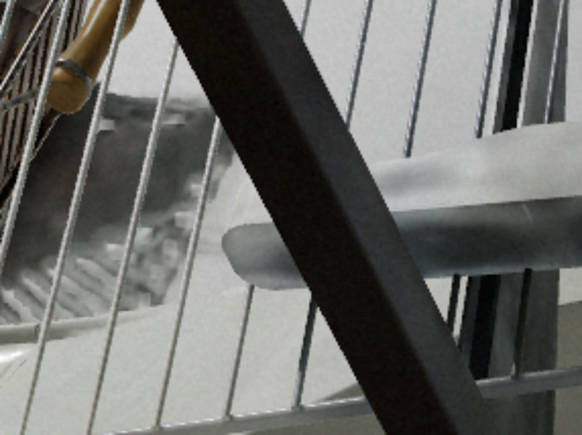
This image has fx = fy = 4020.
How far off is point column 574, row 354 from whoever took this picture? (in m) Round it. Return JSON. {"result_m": 1.6}
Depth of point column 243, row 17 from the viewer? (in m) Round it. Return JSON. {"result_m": 1.1}
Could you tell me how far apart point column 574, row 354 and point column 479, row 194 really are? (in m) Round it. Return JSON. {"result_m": 0.3}
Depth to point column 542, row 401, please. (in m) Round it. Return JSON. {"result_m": 1.4}
